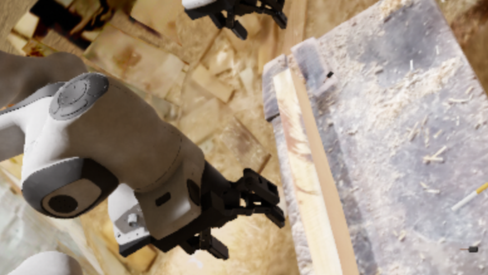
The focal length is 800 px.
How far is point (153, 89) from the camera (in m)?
2.526
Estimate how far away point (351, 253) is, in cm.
134.3
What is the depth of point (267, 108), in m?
1.705
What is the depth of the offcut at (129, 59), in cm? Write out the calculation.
True size ≈ 31.3 cm
Edge pixels: (92, 41), (181, 84)
Size in the image = √((181 - 92)² + (84 - 41)²) = 99 px
Depth = focal length · true size / size in the image = 800 · 31.3 / 99 = 252.9 cm
